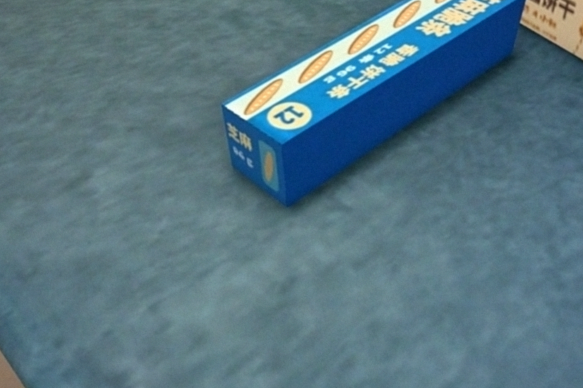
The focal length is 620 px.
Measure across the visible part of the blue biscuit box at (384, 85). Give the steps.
True span ≈ 6.7 cm
Endpoints: (347, 32), (410, 122)
Span in the image = √((410 − 347)² + (122 − 32)²) = 110 px
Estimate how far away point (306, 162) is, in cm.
33.0
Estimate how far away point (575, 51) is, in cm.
41.5
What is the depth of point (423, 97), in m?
0.376
